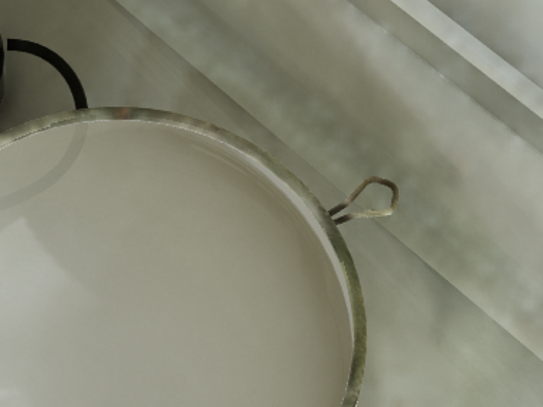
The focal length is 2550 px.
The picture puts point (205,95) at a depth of 117.7 cm.
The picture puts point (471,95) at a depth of 106.3 cm.
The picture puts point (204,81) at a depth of 118.2 cm.
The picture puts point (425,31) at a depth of 108.4 cm.
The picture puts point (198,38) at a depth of 119.4 cm.
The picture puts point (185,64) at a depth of 118.8 cm.
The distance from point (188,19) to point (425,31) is 15.5 cm.
